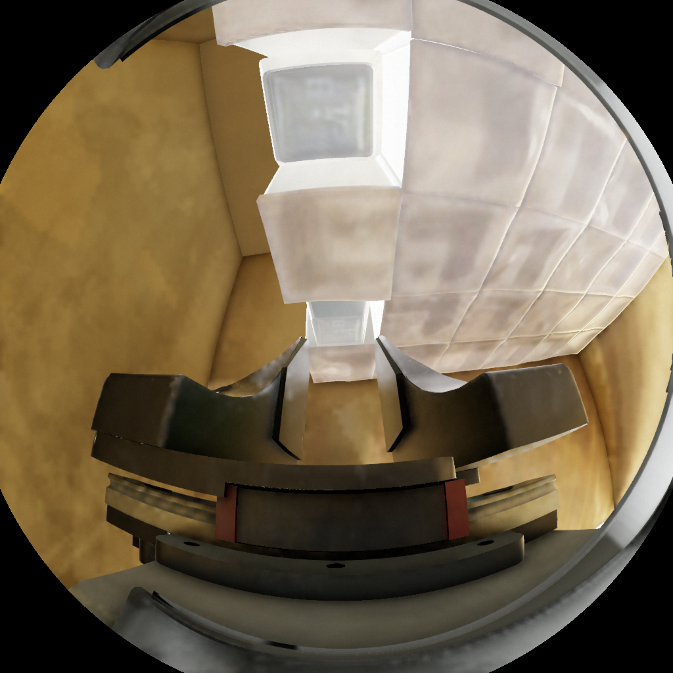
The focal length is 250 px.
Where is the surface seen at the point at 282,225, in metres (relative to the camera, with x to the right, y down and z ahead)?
(-0.019, -0.039, 0.083)

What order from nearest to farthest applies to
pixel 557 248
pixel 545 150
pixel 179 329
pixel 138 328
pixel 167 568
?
1. pixel 167 568
2. pixel 545 150
3. pixel 557 248
4. pixel 138 328
5. pixel 179 329

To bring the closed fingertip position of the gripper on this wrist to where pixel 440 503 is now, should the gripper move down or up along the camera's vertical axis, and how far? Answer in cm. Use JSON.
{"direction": "down", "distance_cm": 2.1}

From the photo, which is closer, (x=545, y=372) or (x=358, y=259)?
(x=545, y=372)

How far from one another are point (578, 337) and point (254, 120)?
0.369m

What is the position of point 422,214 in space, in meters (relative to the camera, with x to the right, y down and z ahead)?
(0.030, -0.043, 0.080)

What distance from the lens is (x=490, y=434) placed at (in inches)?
1.21

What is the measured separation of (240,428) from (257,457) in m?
0.016

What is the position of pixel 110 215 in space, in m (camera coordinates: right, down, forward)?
(-0.114, -0.061, 0.082)

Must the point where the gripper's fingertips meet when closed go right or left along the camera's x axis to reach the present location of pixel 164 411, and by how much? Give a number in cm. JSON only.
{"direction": "left", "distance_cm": 2.7}

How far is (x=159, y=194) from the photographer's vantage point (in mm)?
120

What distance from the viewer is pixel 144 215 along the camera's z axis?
110mm

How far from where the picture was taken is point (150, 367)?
0.128 m

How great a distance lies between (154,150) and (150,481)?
8.12 inches

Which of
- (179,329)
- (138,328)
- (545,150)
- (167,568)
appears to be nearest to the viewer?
(167,568)

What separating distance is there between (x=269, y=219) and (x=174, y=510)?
0.285ft

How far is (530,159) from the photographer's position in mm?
53

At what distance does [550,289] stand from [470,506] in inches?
5.85

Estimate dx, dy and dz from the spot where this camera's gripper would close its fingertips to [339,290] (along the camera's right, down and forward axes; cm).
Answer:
(-0.1, -2.0, -3.3)

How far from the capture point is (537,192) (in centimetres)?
6.4

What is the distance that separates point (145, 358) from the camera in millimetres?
123

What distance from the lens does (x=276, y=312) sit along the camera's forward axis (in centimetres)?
25.2

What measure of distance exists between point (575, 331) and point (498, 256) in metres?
0.154

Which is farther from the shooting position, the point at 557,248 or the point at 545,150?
the point at 557,248

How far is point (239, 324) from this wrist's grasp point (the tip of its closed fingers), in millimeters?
146

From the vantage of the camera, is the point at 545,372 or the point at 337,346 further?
the point at 337,346

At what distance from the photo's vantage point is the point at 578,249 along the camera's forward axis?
0.284 feet
